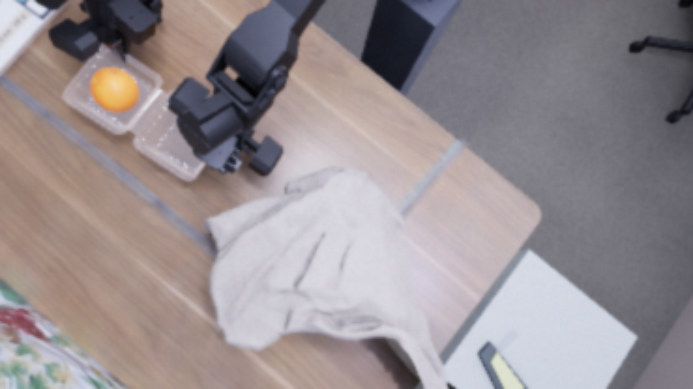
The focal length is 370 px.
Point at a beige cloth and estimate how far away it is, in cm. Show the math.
Location: (266, 285)
Edge pixels: (228, 344), (411, 291)
Span in the image = sqrt((411 - 228)^2 + (344 - 291)^2) = 191 px
True span ≈ 28.9 cm
Distance = focal length * true span / span in the image = 370 * 28.9 / 191 = 56.0 cm
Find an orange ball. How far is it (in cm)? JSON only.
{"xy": [103, 85], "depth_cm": 61.5}
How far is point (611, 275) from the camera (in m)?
1.611
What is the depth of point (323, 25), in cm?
167.0
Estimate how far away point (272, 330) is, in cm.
52.8
